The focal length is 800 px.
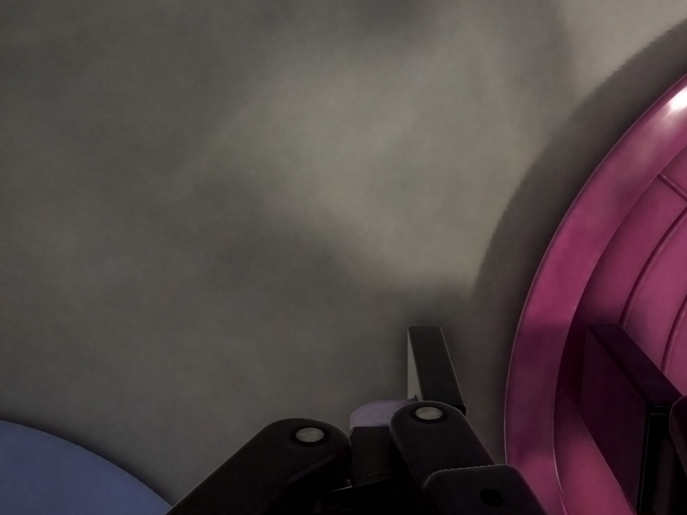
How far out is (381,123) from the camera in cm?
16.5

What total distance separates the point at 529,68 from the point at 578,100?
1.2 centimetres

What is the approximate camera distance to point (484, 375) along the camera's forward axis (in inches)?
7.02

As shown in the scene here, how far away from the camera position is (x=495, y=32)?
6.26 inches

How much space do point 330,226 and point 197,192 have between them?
0.029m

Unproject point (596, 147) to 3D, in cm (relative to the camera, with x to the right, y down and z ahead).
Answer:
(5.2, -2.3, 16.4)

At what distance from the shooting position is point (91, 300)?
17.7cm

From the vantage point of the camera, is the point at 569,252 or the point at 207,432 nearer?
the point at 569,252

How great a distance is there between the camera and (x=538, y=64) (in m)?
0.160

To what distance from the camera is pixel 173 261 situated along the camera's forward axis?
6.85 inches

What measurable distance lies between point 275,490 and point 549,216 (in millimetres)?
92

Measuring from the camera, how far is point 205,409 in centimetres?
18.3

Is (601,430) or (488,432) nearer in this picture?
(601,430)

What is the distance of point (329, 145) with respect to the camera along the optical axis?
0.545 feet

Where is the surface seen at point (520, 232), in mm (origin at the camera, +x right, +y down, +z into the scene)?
(38, -5, 170)

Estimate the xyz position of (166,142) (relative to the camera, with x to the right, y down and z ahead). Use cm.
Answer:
(-3.7, -2.4, 16.7)

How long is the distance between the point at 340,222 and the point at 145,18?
0.057m

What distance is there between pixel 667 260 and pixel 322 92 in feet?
0.261

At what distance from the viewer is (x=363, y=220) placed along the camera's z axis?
0.170m
